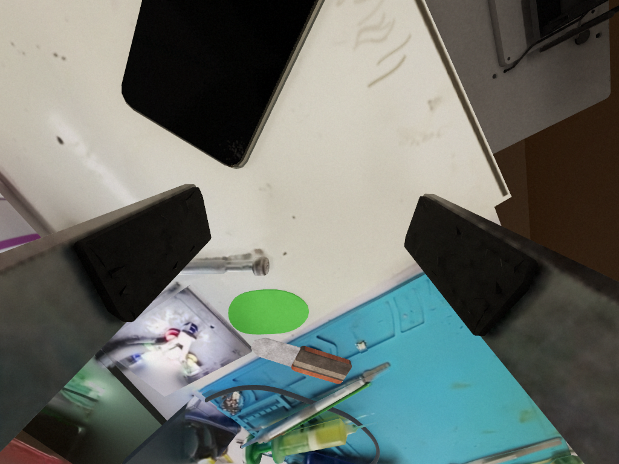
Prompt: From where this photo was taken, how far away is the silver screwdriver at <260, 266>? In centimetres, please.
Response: 14.2

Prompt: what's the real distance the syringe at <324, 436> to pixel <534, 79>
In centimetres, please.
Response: 83.0

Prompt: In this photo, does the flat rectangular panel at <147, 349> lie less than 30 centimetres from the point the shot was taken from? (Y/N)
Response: Y

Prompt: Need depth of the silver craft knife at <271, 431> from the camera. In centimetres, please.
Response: 20.2

